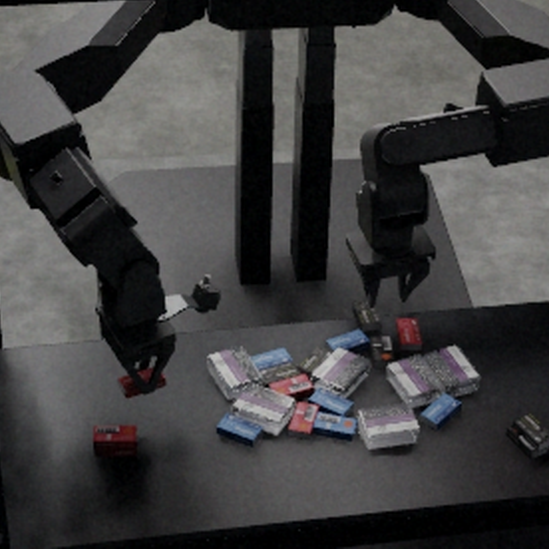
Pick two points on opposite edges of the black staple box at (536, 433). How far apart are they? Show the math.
True span ≈ 5.3 cm
Endpoints: (518, 417), (548, 445)
Span in pixels = √((548 − 518)² + (445 − 417)²) = 41 px
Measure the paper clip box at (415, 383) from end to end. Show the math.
True span ≈ 7.2 cm
Endpoints: (398, 360), (431, 403)
Span in pixels = √((431 − 398)² + (403 − 360)²) = 54 px
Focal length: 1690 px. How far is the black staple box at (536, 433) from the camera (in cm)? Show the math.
Distance from the camera = focal length × true span ÷ span in pixels = 1690 × 5.3 ÷ 41 = 218.5 cm
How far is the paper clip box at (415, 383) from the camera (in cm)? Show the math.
Distance from the camera = focal length × true span ÷ span in pixels = 1690 × 7.2 ÷ 54 = 225.3 cm
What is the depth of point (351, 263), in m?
2.858
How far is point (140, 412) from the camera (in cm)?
210.4
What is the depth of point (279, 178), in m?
3.038
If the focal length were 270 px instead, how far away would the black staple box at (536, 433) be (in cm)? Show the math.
Distance from the camera = focal length × true span ÷ span in pixels = 270 × 5.3 ÷ 41 = 34.9 cm
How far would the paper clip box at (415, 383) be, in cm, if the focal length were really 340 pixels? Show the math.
Distance from the camera = focal length × true span ÷ span in pixels = 340 × 7.2 ÷ 54 = 45.3 cm
